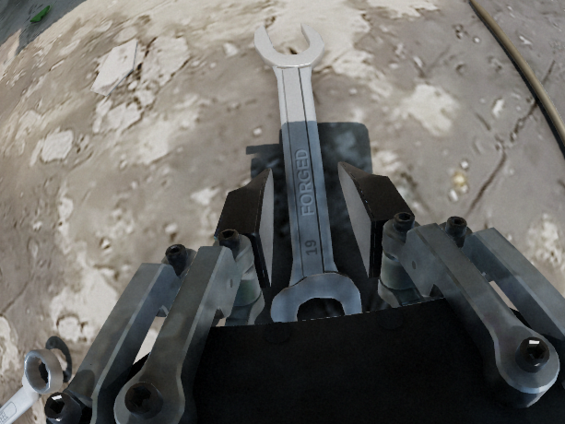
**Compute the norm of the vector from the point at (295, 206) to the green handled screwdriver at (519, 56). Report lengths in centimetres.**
16.9 centimeters.

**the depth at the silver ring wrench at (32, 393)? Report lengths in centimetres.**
11.4 centimeters.

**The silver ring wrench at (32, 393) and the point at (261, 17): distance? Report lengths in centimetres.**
26.8 centimeters.

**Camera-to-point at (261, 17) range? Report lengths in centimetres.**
16.9 centimeters.

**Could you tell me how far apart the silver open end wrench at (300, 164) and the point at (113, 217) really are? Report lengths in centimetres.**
10.2 centimeters.

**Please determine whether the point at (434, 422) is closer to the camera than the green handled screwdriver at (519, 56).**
Yes.

